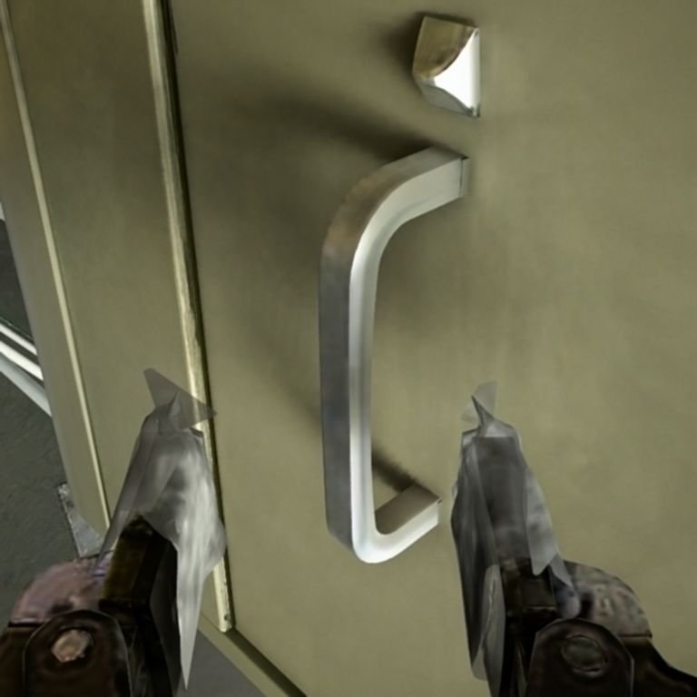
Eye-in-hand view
end effector lateral offset to pixel 354,430: right: 0.1 inches
approach-axis distance from the fingertips to pixel 158,353: 4.4 inches
pixel 310,498 depth (from camera): 9.8 inches
end effector lateral offset to pixel 158,353: left: 2.4 inches
